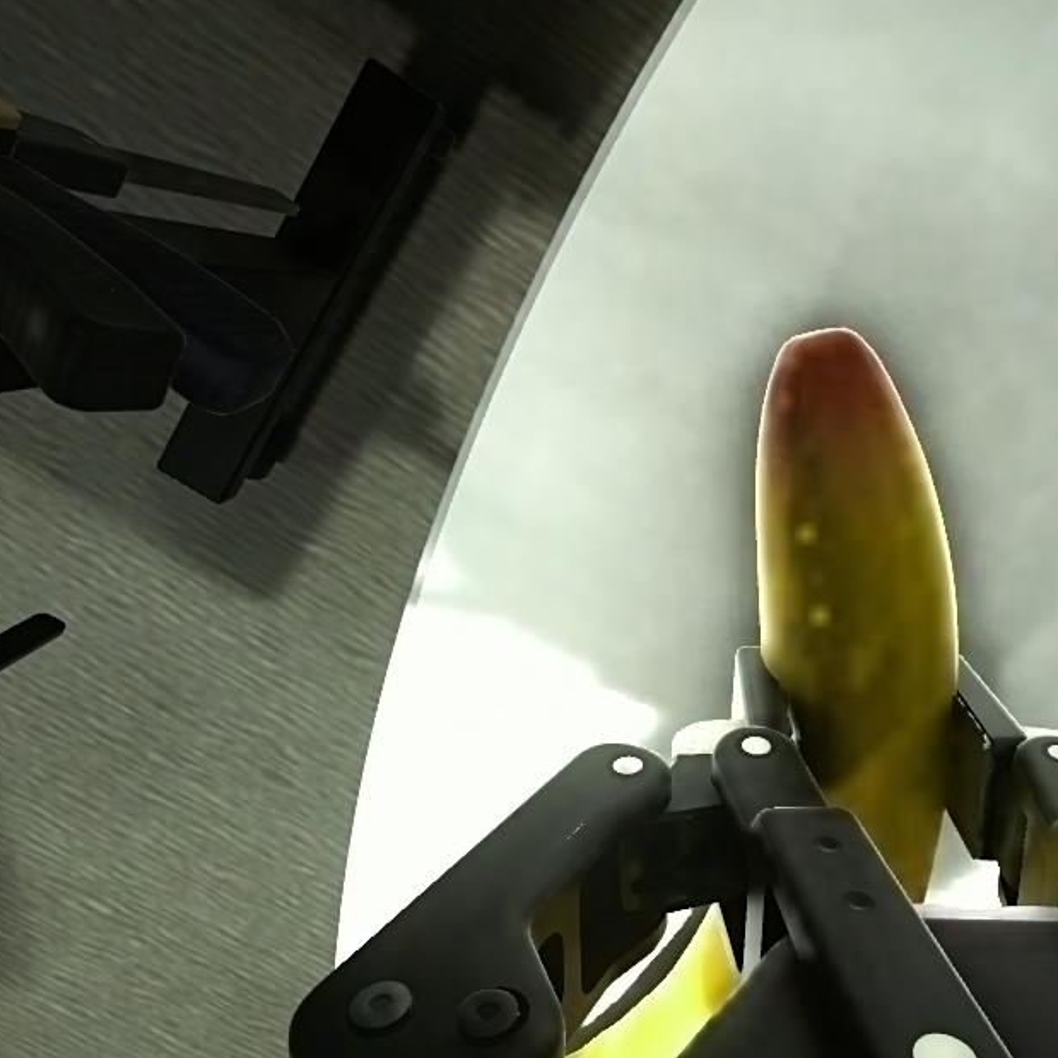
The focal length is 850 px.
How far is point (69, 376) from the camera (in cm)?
14.8
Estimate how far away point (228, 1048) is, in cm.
113.8
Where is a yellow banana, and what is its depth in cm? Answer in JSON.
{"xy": [838, 458], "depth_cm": 13.5}
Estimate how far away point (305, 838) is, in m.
1.05
